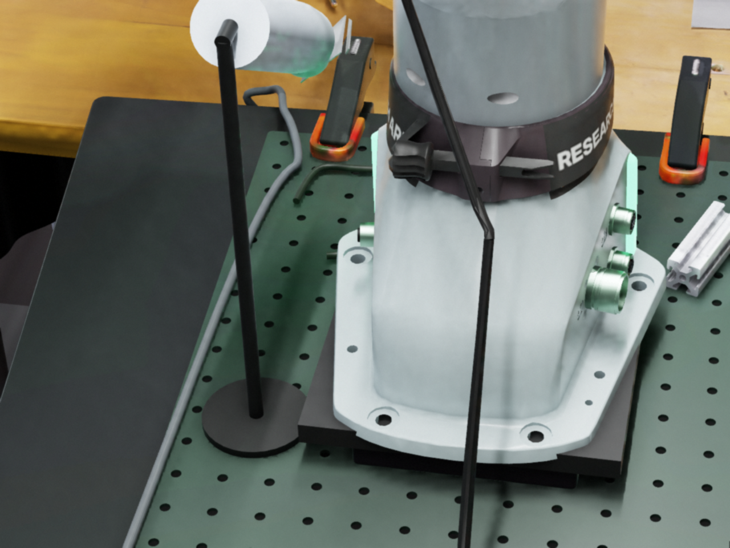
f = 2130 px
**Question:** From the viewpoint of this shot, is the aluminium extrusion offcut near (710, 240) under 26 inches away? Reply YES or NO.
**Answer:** NO

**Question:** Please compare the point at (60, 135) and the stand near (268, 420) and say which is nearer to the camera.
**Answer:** the stand near (268, 420)

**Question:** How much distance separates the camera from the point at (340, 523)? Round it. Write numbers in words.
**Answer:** forty-three inches

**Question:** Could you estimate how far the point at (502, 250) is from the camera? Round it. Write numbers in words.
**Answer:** forty-three inches

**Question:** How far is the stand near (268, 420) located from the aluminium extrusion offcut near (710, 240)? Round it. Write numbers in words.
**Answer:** eleven inches

